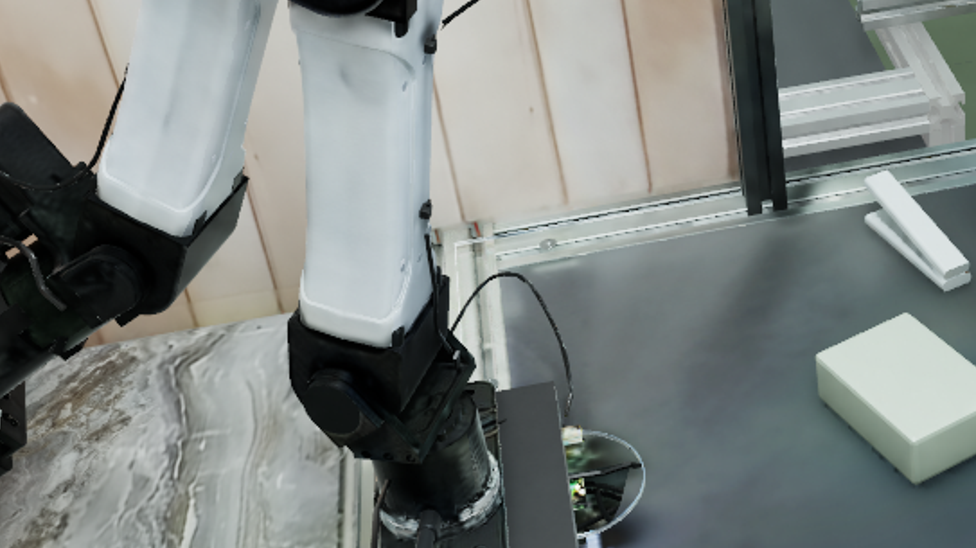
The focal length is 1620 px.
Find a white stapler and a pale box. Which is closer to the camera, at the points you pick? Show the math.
White stapler: pixel (917, 230), depth ≈ 109.0 cm
Pale box: pixel (906, 378), depth ≈ 95.2 cm
Compare the depths: 95.2 < 109.0
Closer: pale box
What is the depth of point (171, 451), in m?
1.029
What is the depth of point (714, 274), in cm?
112.1
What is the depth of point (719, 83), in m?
1.170
